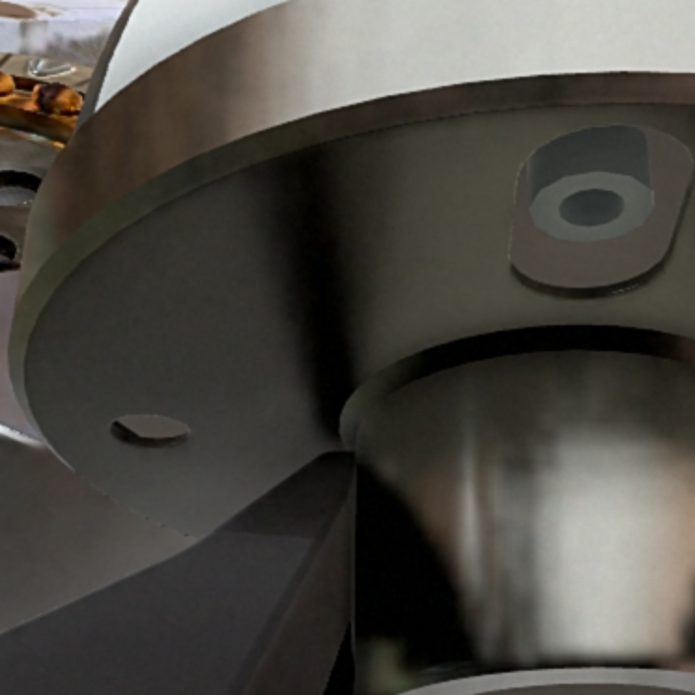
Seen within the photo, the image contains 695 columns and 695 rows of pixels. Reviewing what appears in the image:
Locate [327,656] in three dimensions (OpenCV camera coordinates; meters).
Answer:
(-0.001, 0.018, 0.076)

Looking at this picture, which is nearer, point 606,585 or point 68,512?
point 606,585

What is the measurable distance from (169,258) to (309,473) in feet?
0.066

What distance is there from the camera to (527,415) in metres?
0.085

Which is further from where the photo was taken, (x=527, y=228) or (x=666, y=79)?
(x=527, y=228)

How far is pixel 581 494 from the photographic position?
8.1cm

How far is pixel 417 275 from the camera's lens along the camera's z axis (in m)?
0.081

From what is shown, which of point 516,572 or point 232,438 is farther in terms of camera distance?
point 232,438

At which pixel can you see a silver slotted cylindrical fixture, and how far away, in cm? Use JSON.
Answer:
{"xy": [568, 510], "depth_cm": 8.1}

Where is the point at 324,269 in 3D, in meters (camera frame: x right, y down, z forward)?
(-0.001, -0.005, 0.080)

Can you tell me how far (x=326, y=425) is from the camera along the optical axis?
0.328 feet

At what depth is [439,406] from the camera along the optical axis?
88 mm

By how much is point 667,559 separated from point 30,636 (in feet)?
0.135

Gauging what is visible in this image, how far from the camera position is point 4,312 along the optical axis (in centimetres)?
24.9

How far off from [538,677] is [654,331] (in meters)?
0.024

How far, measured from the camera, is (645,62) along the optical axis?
6.5cm

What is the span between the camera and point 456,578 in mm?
82

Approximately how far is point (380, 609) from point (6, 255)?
26.6 centimetres
